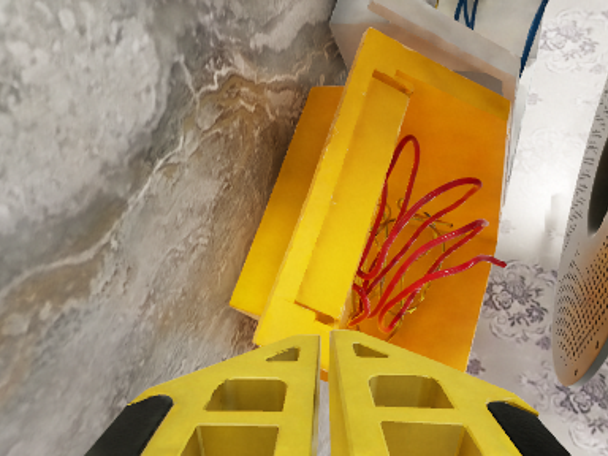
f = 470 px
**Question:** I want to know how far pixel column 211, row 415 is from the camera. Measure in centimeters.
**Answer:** 6.1

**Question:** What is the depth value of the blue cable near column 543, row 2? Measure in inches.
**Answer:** 8.1

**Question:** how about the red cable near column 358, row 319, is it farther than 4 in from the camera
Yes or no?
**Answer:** yes

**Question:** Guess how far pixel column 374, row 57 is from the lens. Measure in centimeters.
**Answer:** 17.1

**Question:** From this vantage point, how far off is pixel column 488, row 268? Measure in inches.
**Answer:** 11.5

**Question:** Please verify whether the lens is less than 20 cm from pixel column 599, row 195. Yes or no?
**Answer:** no

